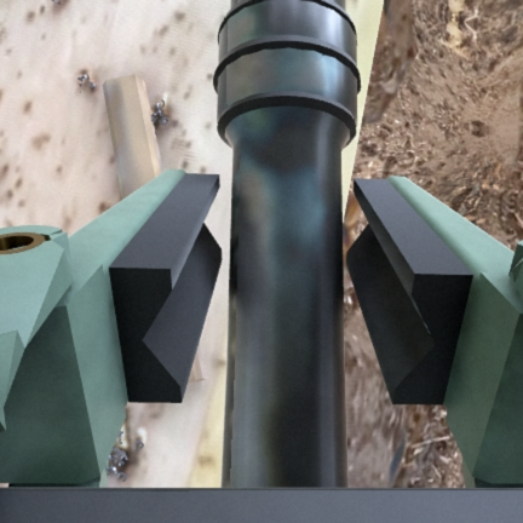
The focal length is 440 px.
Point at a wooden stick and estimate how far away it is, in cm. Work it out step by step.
Location: (127, 128)
Edge pixels: (111, 139), (154, 131)
Span in pixels = √((154 − 111)² + (139 − 131)²) = 44 px
Real span ≈ 1.5 cm
Depth = focal length × real span / span in pixels = 440 × 1.5 / 44 = 15.0 cm
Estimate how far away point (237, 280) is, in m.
0.09
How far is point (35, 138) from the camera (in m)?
0.17
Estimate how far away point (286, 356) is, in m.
0.08
